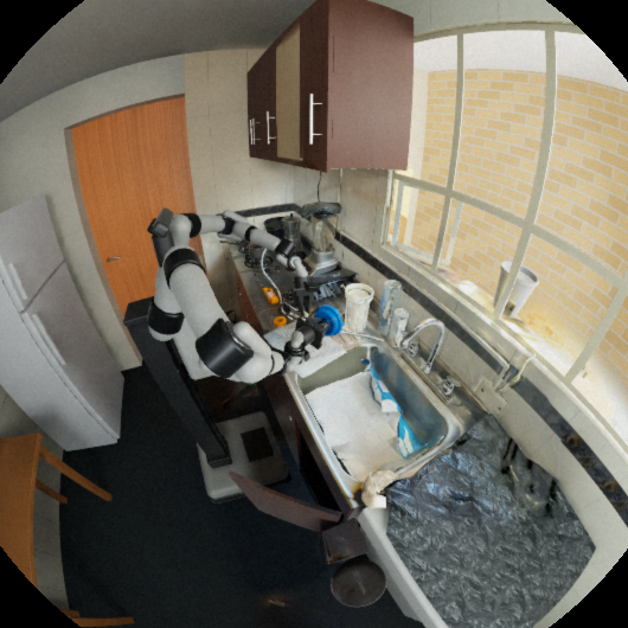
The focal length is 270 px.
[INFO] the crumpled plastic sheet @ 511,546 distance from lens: 385 mm
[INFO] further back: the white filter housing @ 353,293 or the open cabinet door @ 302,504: The white filter housing
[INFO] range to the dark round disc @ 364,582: 576 mm
